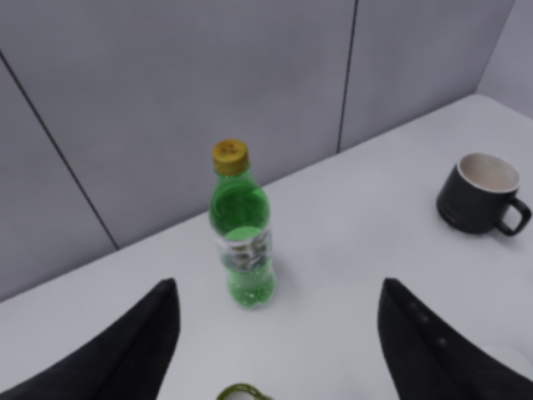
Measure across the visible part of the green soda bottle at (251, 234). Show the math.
Physical size ≈ 5.8 cm
Endpoints: (215, 241), (271, 231)
Apparent size = √((271 - 215)² + (241 - 231)²) = 57 px
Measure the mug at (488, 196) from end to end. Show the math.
Physical size ≈ 11.8 cm
Endpoints: (470, 234), (507, 160)
Apparent size = √((507 - 470)² + (234 - 160)²) = 83 px
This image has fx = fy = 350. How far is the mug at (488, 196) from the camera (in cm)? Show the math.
Depth = focal length · physical size / apparent size = 350 · 11.8 / 83 = 49.8 cm
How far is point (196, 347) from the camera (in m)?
0.417
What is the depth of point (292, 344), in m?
0.417
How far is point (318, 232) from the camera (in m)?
0.531
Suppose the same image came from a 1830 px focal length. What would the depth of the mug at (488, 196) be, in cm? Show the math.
Depth = focal length · physical size / apparent size = 1830 · 11.8 / 83 = 260.2 cm
